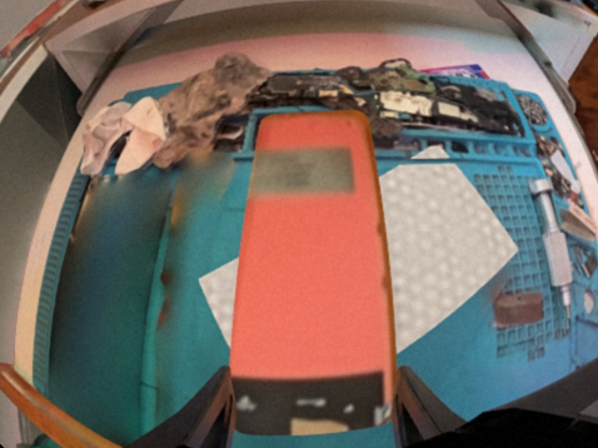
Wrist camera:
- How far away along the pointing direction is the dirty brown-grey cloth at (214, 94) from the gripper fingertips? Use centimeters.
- That'd be 15.5 cm.
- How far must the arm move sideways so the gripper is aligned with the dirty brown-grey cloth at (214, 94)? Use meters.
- Something like 0.079 m left.
